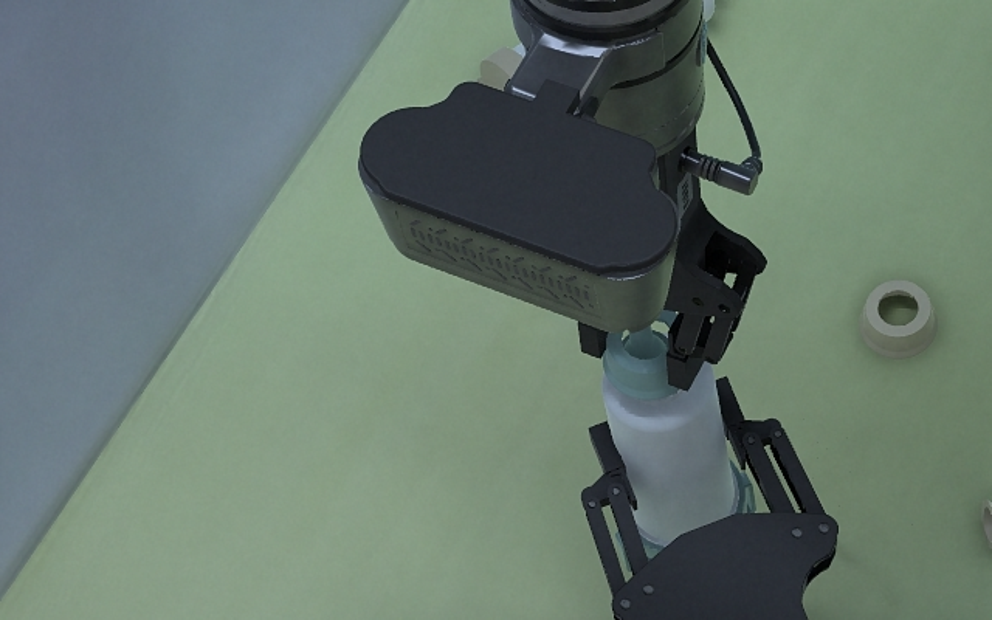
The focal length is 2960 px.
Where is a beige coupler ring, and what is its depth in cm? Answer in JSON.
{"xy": [921, 337], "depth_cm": 133.4}
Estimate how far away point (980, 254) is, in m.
1.360
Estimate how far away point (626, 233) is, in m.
0.845
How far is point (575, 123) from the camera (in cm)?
86.9
